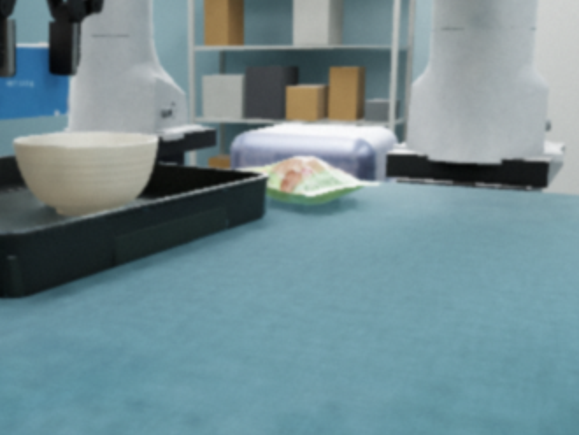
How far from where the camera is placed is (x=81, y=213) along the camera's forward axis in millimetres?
595

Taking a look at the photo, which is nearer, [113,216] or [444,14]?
[113,216]

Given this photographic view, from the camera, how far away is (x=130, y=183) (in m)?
0.588

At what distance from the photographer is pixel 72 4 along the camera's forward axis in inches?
20.52

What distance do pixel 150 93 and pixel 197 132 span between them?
118 mm

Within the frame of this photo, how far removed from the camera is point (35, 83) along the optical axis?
0.531 meters

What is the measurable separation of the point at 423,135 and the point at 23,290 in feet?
1.848

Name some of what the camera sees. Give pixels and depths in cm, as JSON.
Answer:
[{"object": "cream bowl", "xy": [53, 176], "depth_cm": 56.3}, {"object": "pale green snack bag", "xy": [299, 183], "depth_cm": 65.4}]

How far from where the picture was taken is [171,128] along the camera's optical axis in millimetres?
1094

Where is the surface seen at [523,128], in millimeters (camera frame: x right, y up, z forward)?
(247, 94, 823)

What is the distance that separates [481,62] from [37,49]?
0.474m

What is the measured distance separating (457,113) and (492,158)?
6.1cm

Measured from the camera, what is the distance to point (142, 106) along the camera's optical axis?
3.343ft

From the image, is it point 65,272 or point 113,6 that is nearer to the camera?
point 65,272

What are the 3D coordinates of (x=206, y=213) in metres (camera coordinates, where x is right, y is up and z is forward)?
(-0.060, 0.003, 0.535)

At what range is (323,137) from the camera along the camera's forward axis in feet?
3.357

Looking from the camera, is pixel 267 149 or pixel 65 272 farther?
pixel 267 149

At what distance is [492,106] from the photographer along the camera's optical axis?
0.814 metres
